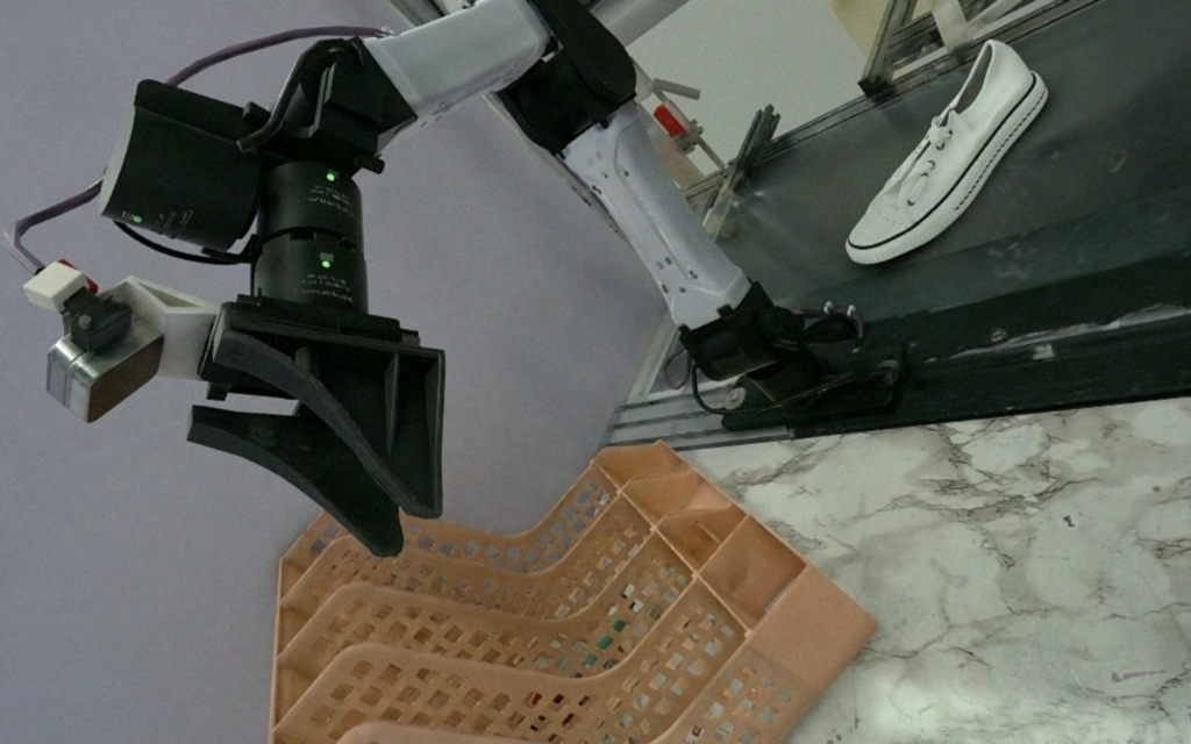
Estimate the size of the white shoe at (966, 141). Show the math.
Actual size ≈ 24.4 cm
Edges: (880, 261), (1023, 62)
Size in pixels = sqrt((1023 - 880)^2 + (261 - 62)^2) = 245 px
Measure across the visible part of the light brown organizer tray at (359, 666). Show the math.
Actual size ≈ 46.0 cm
Edges: (278, 591), (843, 591)
Size in pixels = 843 - 278 = 565 px
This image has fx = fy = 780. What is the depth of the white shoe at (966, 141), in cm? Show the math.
Depth = focal length * actual size / size in pixels = 780 * 24.4 / 245 = 77.7 cm
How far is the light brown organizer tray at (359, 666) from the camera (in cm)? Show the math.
Depth = focal length * actual size / size in pixels = 780 * 46.0 / 565 = 63.5 cm
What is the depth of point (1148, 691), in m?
0.429
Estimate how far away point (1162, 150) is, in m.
0.652
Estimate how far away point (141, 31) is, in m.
0.742
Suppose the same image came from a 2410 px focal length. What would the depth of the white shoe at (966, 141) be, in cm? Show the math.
Depth = focal length * actual size / size in pixels = 2410 * 24.4 / 245 = 240.0 cm
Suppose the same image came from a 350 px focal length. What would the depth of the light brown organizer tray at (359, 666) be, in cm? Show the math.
Depth = focal length * actual size / size in pixels = 350 * 46.0 / 565 = 28.5 cm
